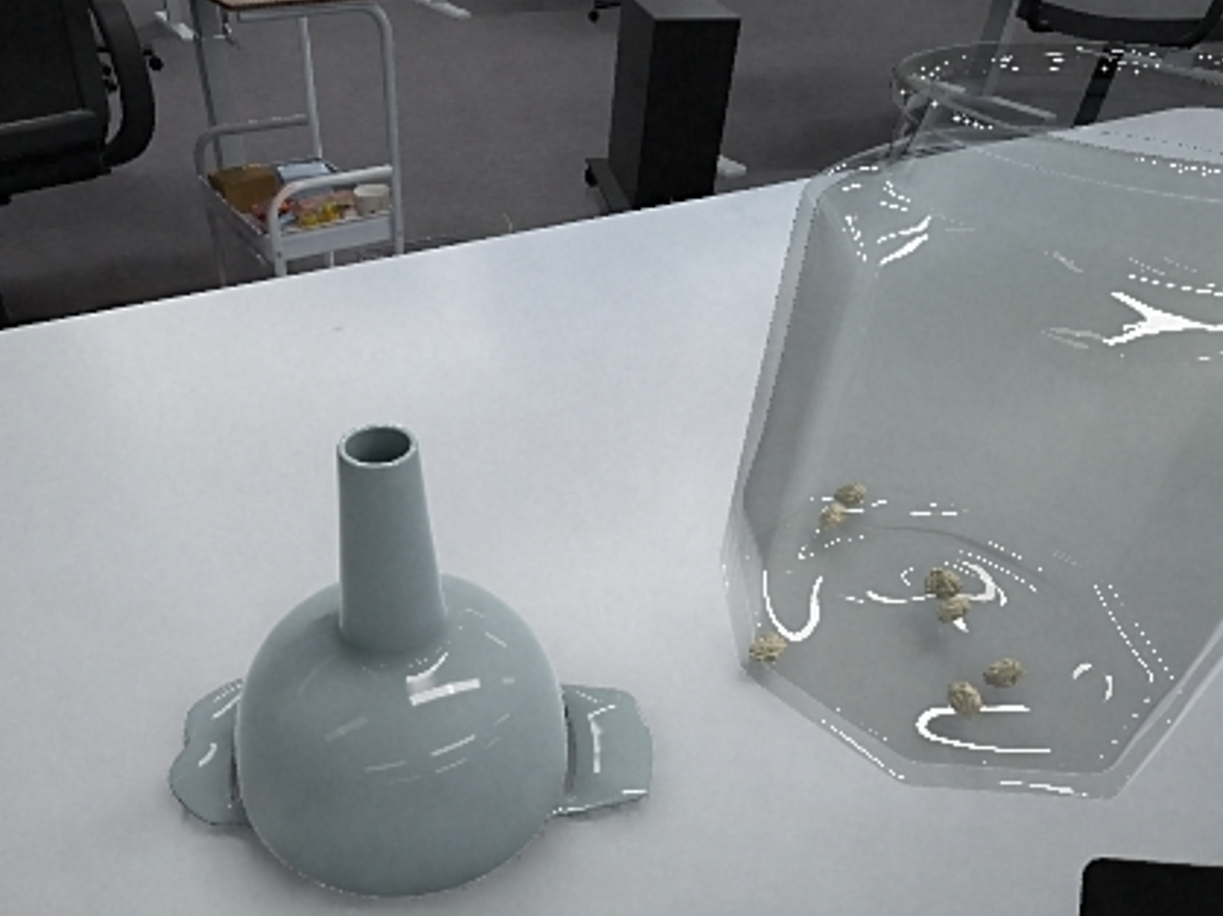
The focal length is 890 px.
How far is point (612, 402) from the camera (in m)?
0.343
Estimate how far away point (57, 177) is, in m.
1.319
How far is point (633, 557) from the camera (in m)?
0.273
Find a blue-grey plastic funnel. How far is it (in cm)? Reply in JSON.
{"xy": [390, 718], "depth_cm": 17.6}
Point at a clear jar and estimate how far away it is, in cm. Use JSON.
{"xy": [987, 428], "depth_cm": 15.7}
